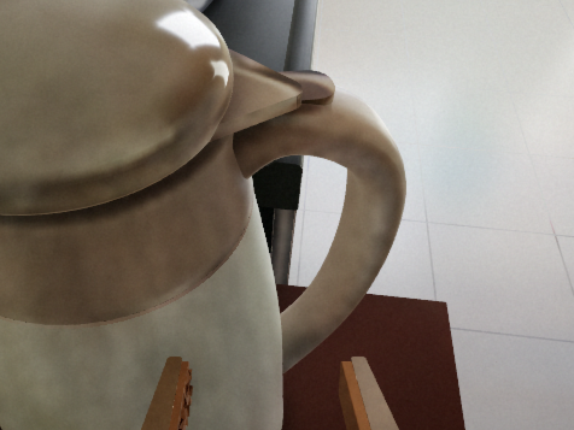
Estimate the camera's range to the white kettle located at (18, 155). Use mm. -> 128 millimeters
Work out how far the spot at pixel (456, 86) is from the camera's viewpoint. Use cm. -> 178.8 centimeters
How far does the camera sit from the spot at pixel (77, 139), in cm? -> 13.1 centimeters
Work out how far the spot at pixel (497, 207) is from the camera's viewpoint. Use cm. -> 142.3 centimeters
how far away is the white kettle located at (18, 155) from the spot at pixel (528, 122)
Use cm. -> 174.8 centimeters
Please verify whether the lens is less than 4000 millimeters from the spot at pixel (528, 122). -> Yes
